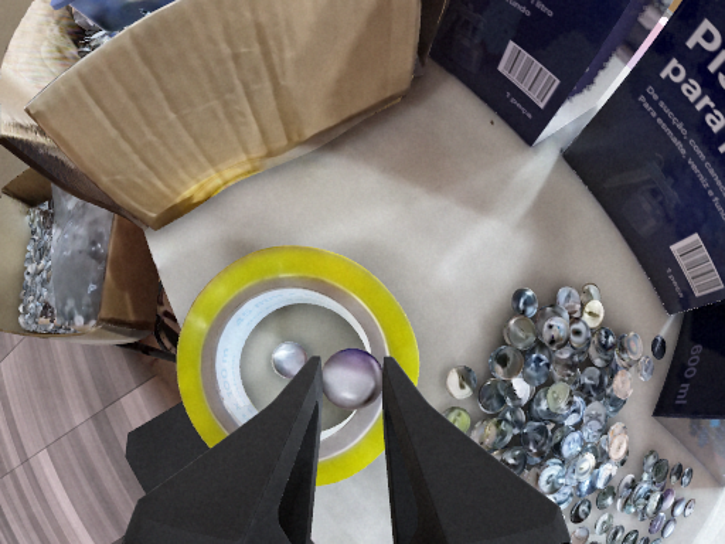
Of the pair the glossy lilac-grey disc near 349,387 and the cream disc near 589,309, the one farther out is the cream disc.
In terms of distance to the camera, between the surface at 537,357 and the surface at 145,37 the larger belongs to the surface at 537,357.
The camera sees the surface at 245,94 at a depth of 6 in.
